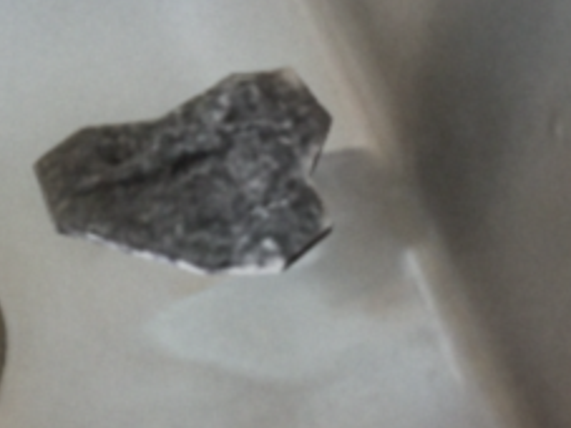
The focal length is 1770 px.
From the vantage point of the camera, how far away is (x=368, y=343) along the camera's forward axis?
2.429 ft

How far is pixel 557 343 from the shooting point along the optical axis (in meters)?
0.658

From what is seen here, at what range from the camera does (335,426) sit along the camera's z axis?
28.47 inches

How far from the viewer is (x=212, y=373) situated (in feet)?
2.411

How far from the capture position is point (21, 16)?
80.9cm

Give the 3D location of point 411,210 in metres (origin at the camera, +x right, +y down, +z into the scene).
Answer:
(0.054, -0.002, 0.765)

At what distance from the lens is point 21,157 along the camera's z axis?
782 millimetres

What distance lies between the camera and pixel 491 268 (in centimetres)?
70.0

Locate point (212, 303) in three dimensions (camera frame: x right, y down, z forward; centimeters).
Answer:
(-3.1, 3.8, 75.0)

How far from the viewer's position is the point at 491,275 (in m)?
0.703

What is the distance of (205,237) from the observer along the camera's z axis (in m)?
0.748

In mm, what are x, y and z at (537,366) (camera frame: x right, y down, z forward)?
(97, 59, 683)
